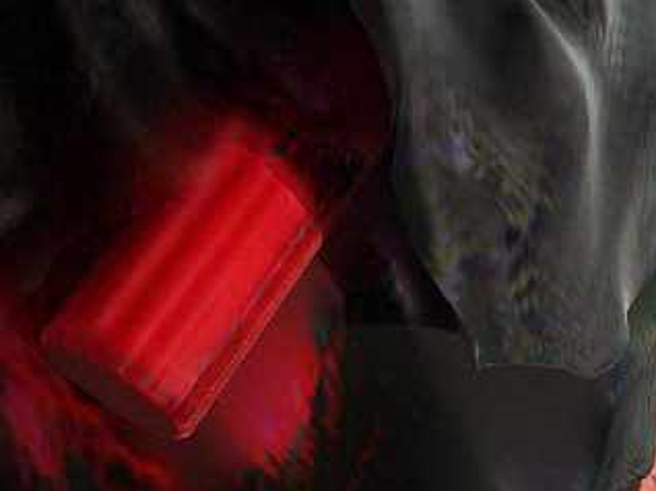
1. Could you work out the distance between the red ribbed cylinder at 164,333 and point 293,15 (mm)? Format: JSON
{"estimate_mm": 79}
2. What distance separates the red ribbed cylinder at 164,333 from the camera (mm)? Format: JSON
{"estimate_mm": 274}
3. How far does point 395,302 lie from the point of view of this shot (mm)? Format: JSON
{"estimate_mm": 374}
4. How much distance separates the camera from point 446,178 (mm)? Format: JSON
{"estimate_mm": 270}
